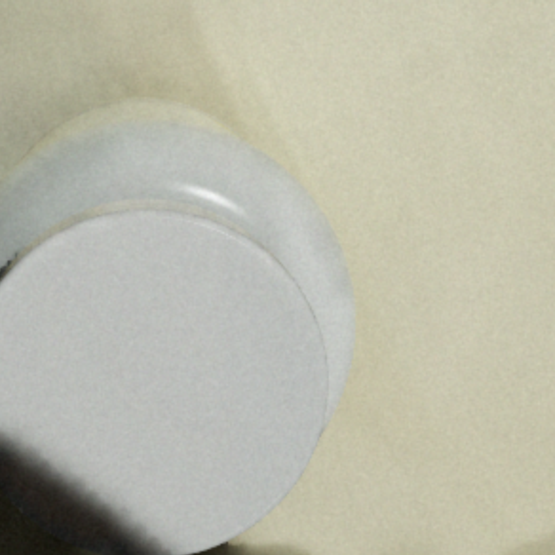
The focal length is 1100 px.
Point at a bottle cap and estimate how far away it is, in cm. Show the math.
Position in the image: (162, 409)
Opposite edges: (18, 509), (273, 253)
Apparent span = sqrt((273 - 18)**2 + (509 - 253)**2) = 361 px
True span ~ 4.0 cm
Depth = focal length * true span / apparent span = 1100 * 4.0 / 361 = 12.2 cm
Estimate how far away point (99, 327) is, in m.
0.120
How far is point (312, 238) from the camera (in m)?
0.141
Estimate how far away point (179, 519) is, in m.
0.126
